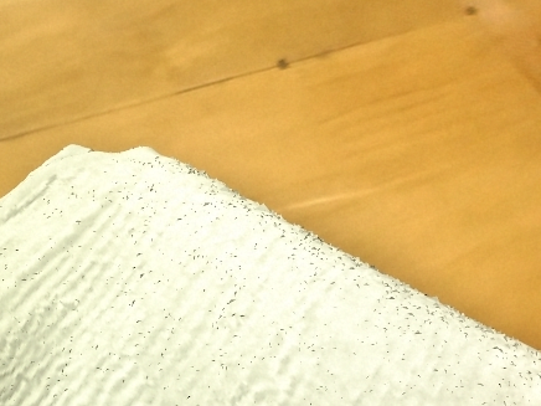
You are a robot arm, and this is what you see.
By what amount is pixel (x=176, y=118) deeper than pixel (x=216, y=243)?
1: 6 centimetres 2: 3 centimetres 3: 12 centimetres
1
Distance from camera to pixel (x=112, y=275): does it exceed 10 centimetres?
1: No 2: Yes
2
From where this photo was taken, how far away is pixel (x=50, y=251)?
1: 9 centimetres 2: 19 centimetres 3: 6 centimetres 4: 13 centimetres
2
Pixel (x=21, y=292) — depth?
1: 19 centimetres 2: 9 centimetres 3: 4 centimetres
1
